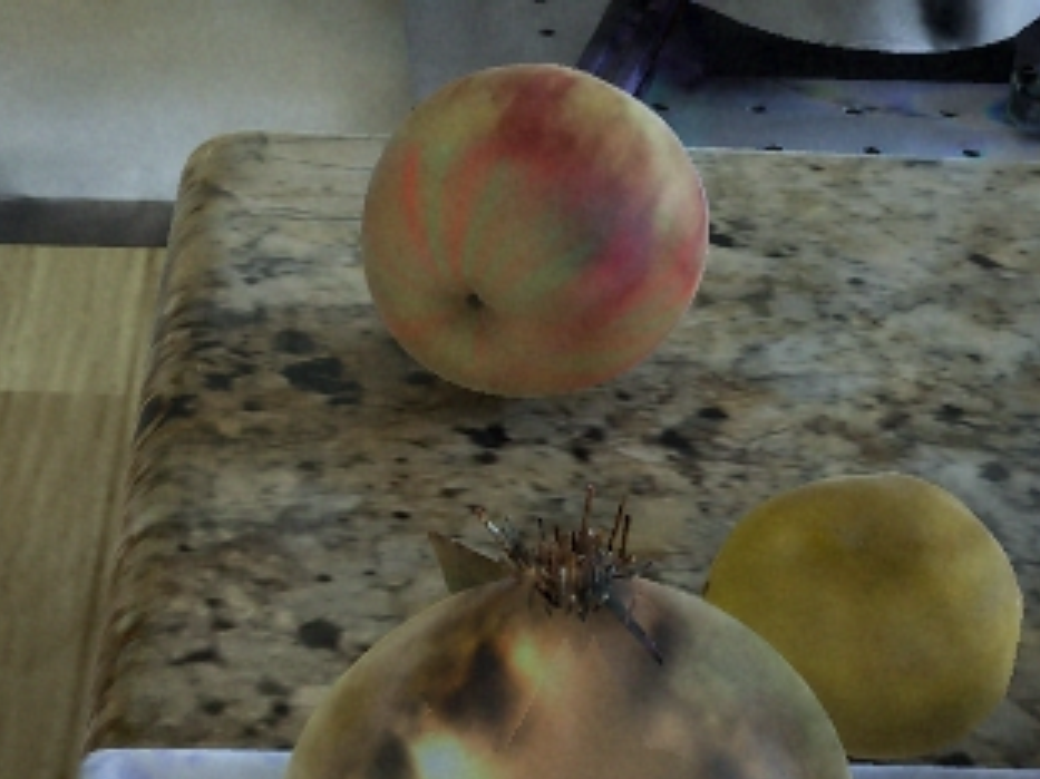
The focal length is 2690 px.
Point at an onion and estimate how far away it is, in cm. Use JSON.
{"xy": [720, 777], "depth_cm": 39.3}
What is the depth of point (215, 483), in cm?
63.2
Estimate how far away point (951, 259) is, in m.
0.750
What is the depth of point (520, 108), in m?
0.628
